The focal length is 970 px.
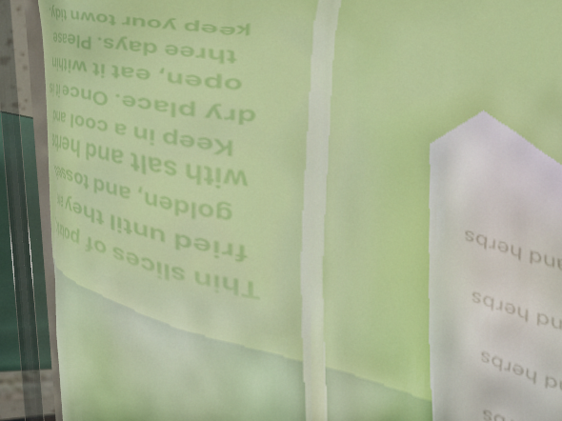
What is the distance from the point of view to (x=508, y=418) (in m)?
0.126

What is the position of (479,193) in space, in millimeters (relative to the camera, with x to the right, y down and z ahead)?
(27, -2, 130)

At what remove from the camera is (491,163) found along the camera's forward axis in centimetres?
13.1

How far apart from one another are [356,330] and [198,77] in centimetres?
4.4

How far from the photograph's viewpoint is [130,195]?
0.475 ft

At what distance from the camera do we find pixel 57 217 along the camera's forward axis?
0.525ft

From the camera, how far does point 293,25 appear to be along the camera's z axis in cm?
13.7

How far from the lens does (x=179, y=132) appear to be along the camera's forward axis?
14.2 cm

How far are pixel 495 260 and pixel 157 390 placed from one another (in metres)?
0.051

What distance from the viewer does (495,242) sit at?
12.9 centimetres

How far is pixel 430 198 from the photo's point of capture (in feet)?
0.428

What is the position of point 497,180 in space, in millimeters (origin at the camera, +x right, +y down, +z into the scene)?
(29, -4, 130)

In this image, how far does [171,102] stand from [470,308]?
5.3cm

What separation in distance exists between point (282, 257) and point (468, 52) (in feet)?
0.126

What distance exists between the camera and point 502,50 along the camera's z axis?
134mm

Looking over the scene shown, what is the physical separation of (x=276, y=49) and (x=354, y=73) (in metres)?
0.012

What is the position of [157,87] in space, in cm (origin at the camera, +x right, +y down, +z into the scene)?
(-1.8, -1.8, 14.5)
